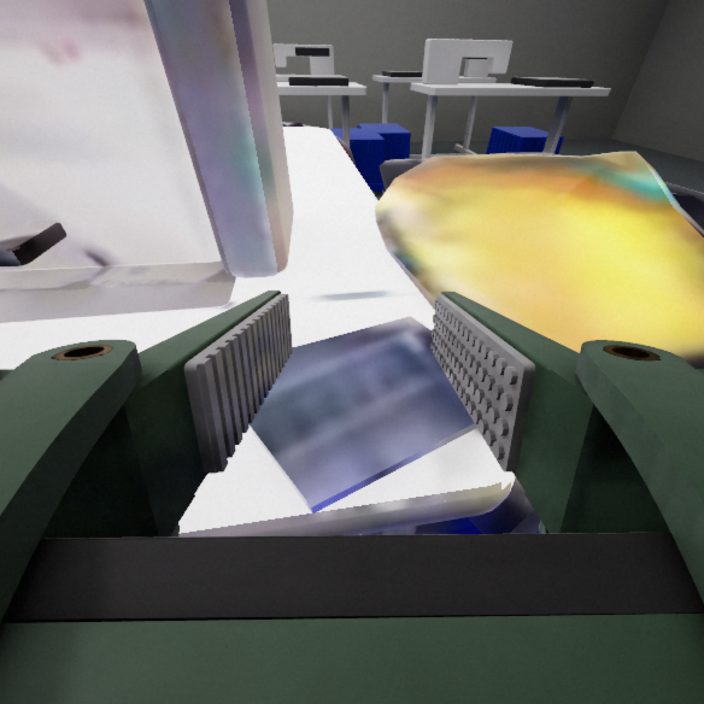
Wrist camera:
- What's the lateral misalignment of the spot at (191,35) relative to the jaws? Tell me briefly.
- Just about 0.073m to the left.
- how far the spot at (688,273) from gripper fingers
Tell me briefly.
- 0.225m in a straight line.
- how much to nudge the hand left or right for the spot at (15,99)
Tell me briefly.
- 0.178m to the left.
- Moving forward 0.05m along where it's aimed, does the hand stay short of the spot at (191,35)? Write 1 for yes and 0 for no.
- 1
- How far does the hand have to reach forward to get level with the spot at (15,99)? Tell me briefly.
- Estimated 0.089m.
